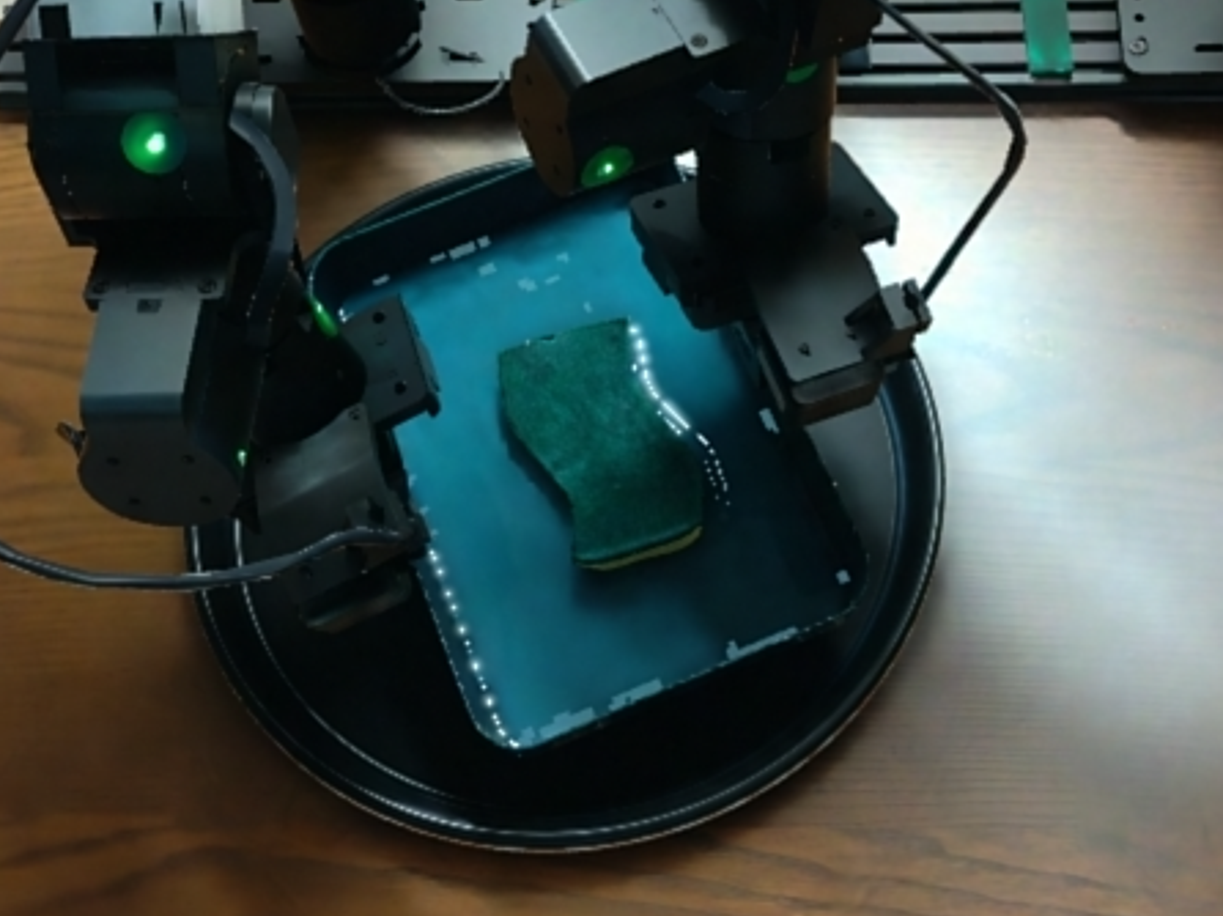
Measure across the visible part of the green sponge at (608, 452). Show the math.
True size ≈ 11.7 cm
Edges: (555, 334), (655, 556)
Size in the image = √((655 - 555)² + (556 - 334)²) = 243 px
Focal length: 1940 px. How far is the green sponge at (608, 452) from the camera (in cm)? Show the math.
Distance = focal length × true size / size in the image = 1940 × 11.7 / 243 = 93.4 cm
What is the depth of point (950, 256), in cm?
75.5
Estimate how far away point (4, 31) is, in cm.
63.1
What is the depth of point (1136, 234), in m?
0.99
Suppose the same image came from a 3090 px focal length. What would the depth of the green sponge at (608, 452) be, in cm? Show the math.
Distance = focal length × true size / size in the image = 3090 × 11.7 / 243 = 148.8 cm
